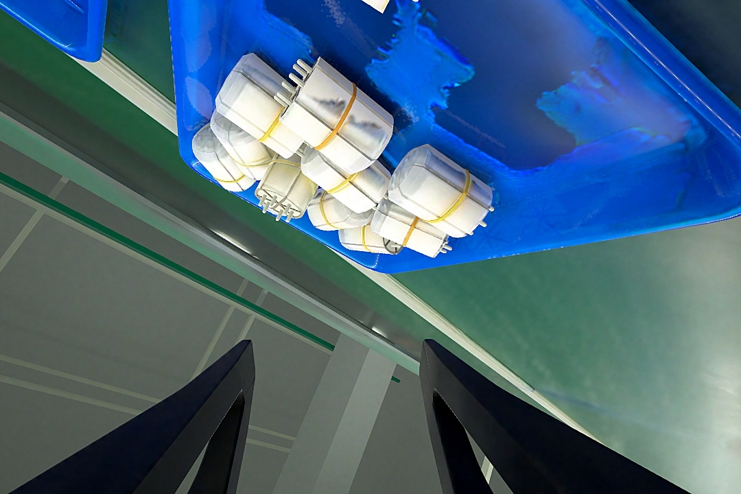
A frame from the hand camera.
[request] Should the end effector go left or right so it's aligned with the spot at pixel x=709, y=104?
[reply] right
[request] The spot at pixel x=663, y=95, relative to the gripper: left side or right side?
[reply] right
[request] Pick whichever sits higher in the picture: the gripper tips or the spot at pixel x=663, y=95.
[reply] the spot at pixel x=663, y=95
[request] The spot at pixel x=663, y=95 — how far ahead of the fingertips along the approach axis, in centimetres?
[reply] 7 centimetres
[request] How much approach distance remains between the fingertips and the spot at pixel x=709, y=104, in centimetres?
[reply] 3 centimetres
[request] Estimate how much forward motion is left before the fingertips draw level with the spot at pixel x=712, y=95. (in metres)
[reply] 0.03 metres
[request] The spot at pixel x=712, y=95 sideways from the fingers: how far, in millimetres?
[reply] 115 millimetres to the right
